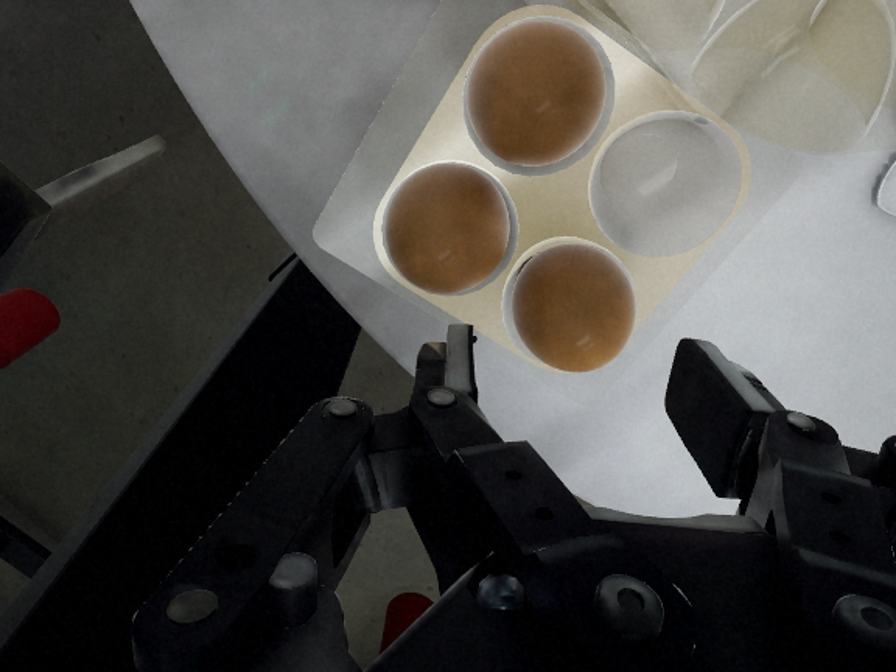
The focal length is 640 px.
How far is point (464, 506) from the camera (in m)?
0.096
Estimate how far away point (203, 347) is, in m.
1.076
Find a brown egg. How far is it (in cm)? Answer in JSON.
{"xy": [571, 294], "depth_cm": 20.1}
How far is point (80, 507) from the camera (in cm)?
124.4
